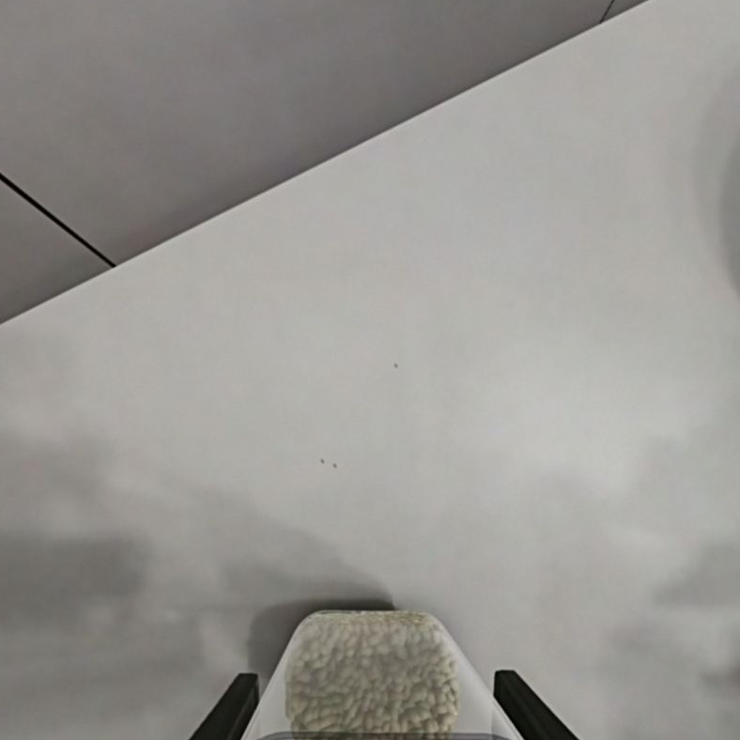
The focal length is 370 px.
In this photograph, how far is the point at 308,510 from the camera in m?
0.163

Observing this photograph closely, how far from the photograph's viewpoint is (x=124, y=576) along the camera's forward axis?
0.151m

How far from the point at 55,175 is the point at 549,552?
294mm

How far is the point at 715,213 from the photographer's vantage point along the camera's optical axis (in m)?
0.212

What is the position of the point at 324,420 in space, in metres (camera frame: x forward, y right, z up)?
(0.174, -0.023, -0.026)

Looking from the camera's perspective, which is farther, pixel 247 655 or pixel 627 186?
pixel 627 186

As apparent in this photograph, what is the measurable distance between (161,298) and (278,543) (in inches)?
5.26

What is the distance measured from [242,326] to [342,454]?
81 millimetres

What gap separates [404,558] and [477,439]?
65mm

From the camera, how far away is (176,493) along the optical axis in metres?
0.161

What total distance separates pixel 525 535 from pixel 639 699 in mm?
81

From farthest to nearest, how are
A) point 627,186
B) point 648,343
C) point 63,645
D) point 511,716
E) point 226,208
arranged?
1. point 226,208
2. point 627,186
3. point 648,343
4. point 63,645
5. point 511,716

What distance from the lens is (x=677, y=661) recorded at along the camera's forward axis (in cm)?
15.7

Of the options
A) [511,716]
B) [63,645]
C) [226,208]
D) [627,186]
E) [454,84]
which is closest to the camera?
[511,716]

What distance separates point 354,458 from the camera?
0.170 metres

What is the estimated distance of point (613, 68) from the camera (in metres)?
0.231

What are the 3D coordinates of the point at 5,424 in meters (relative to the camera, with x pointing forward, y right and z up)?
(0.164, -0.175, -0.028)

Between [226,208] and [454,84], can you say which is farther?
[454,84]

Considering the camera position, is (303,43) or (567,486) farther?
(303,43)

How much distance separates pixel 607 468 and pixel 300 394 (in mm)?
150

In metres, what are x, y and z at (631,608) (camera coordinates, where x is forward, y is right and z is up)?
(0.161, 0.116, -0.109)

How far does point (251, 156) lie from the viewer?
0.763 ft

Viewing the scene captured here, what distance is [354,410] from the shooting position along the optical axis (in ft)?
0.576
